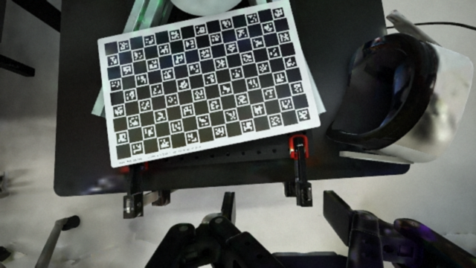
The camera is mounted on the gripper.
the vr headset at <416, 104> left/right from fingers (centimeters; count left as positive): -18
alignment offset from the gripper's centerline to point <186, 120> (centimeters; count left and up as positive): (11, 6)
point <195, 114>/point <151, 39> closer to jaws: point <195, 114>
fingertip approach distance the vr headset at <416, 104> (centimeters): 8
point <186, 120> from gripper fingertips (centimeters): 17
